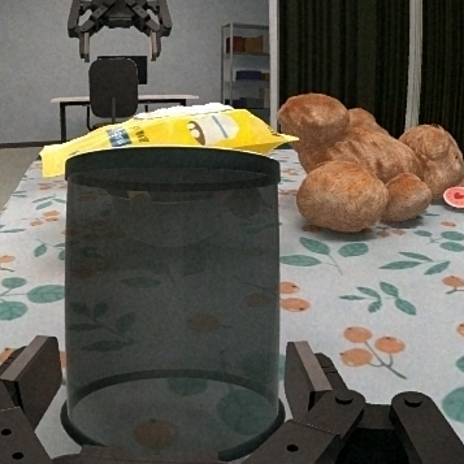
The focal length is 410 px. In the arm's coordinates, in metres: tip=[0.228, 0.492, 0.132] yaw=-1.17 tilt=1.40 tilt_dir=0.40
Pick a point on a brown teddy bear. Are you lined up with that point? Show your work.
Brown teddy bear: pixel (408, 176)
Going straight down, the gripper lands at: (176, 458)
Gap right in the image ≈ 0.275 m
Gap up in the image ≈ 0.347 m
Image right, in the arm's axes = (cos(yaw), sin(yaw)) = (cos(-1.17), sin(-1.17)) = (0.390, -0.921)
Image up, in the arm's axes = (-sin(yaw), cos(yaw)) = (0.921, 0.390)
Move = gap right * image right + gap up * image up = 0.275 * (0.390, -0.921) + 0.347 * (0.921, 0.390) = (0.427, -0.118) m
Goal = tip + move = (0.228, 0.492) + (0.427, -0.118) = (0.655, 0.374) m
Length of the move = sqrt(0.427^2 + (-0.118)^2) = 0.443 m
Lined up (within 0.02 m)? 0.443 >= 0.02, so no
